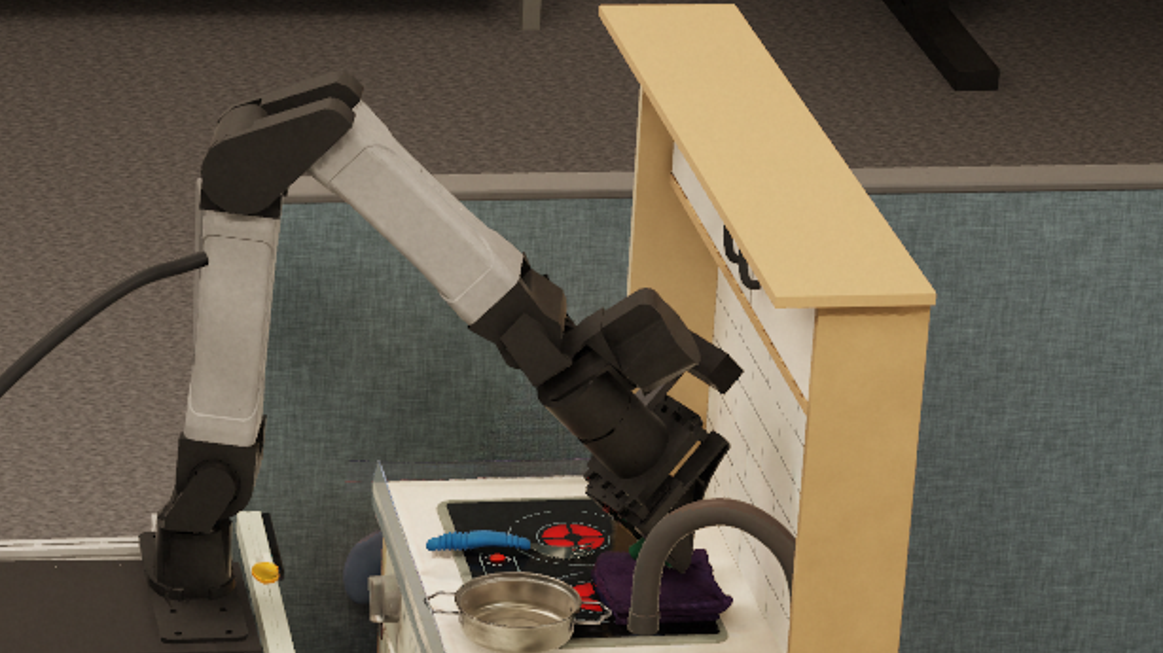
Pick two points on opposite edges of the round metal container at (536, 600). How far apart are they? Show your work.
Physical size ~ 13.2 cm
Edges: (445, 613), (611, 613)
Size in pixels = 611 - 445 = 166 px
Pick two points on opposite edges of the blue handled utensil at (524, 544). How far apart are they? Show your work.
Physical size ~ 13.5 cm
Edges: (430, 539), (592, 549)
Size in pixels = sqrt((592 - 430)**2 + (549 - 539)**2) = 162 px
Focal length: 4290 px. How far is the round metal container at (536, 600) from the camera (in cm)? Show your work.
Depth = focal length * physical size / size in pixels = 4290 * 13.2 / 166 = 341.1 cm
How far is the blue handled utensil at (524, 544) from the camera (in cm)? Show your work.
Depth = focal length * physical size / size in pixels = 4290 * 13.5 / 162 = 357.5 cm
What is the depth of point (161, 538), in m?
3.42
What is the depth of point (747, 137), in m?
3.23
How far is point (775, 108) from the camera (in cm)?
329.6
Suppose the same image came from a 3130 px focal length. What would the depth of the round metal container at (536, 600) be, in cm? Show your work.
Depth = focal length * physical size / size in pixels = 3130 * 13.2 / 166 = 248.9 cm
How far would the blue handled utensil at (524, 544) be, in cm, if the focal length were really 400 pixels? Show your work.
Depth = focal length * physical size / size in pixels = 400 * 13.5 / 162 = 33.3 cm
